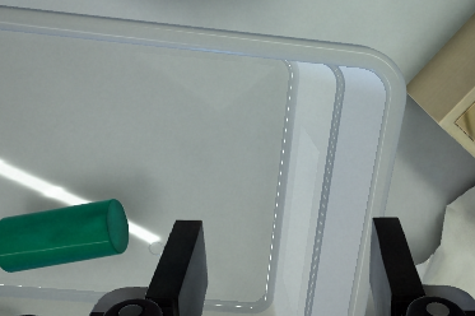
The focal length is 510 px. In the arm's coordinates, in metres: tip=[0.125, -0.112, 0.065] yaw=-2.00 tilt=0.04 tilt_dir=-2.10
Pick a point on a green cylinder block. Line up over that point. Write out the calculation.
Green cylinder block: pixel (56, 237)
Where the gripper would land: (283, 121)
Error right in the picture ~ -0.114 m
Error up in the picture ~ -0.050 m
Picture right, in the arm's axes = (cos(yaw), sin(yaw)) = (cos(-2.00), sin(-2.00)) = (-0.416, -0.909)
Picture up, in the arm's axes = (-sin(yaw), cos(yaw)) = (0.909, -0.416)
Move = error right * picture right + error up * picture up = -0.114 * (-0.416, -0.909) + (-0.050) * (0.909, -0.416) = (0.002, 0.124) m
Target = tip + move = (0.125, -0.112) + (0.002, 0.124) = (0.127, 0.012) m
Distance to move = sqrt(0.002**2 + 0.124**2) = 0.124 m
Lined up already (within 0.02 m)? 0.124 >= 0.02, so no
